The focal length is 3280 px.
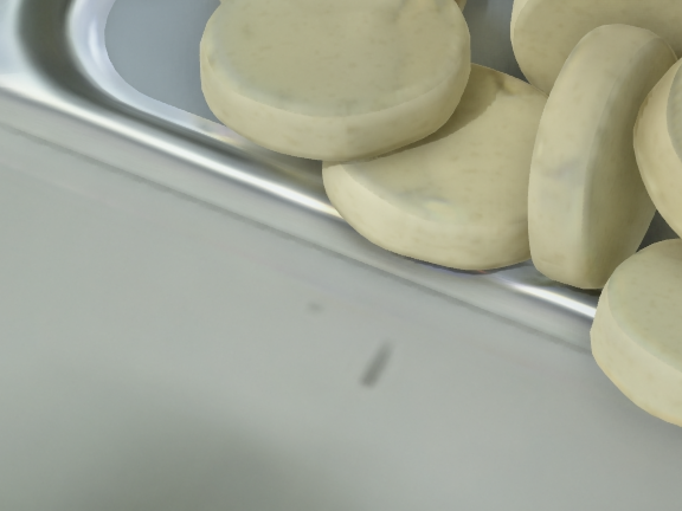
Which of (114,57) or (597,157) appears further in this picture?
(114,57)

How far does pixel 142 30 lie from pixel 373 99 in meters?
0.073

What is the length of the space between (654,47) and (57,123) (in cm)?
12.2

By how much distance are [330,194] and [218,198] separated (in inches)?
0.91

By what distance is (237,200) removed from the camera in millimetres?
648

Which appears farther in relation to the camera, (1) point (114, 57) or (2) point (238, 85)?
(1) point (114, 57)

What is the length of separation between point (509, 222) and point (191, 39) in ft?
0.297

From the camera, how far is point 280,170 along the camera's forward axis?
653 millimetres

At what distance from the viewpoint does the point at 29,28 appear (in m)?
0.671

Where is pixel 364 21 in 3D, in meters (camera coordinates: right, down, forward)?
(0.005, -0.046, 0.646)

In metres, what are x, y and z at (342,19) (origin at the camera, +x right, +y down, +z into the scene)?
(0.000, -0.047, 0.647)

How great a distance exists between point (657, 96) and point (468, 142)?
0.143 feet

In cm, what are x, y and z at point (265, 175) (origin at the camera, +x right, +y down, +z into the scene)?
(-1.5, -1.6, 65.1)

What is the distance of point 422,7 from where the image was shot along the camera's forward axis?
0.649m

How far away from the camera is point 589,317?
633 millimetres

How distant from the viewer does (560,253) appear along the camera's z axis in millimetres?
620

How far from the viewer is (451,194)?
2.074ft

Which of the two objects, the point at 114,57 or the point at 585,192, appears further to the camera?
the point at 114,57

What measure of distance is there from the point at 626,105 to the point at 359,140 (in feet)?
0.172

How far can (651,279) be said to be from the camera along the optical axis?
24.37 inches

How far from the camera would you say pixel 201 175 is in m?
0.651
